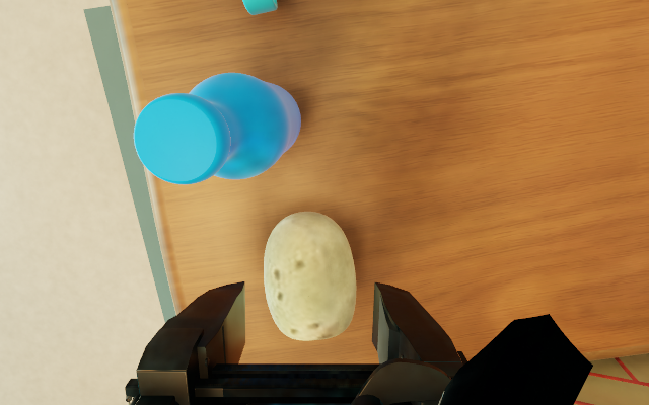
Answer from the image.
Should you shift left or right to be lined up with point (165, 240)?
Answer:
left
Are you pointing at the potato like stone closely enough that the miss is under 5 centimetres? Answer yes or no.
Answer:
yes
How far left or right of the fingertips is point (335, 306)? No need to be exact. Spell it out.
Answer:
right: one centimetre
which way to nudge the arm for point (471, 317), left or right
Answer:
right
